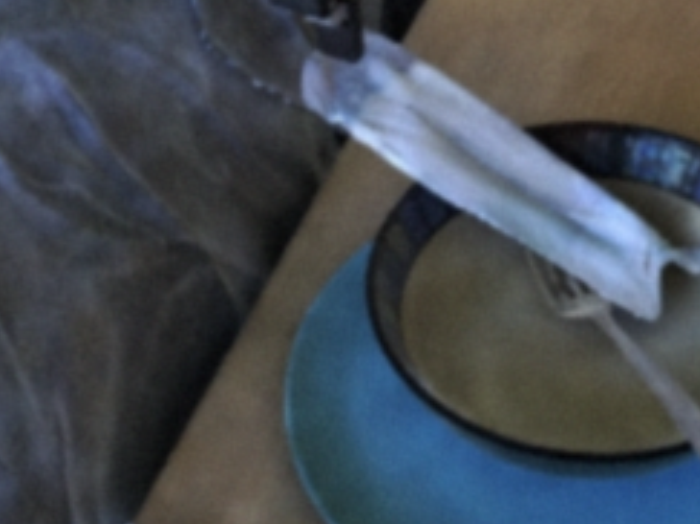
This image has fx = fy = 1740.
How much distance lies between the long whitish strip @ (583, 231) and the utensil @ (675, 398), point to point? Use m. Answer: 0.12
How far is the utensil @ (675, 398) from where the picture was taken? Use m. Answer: 0.73
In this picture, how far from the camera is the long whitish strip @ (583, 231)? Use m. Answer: 0.82
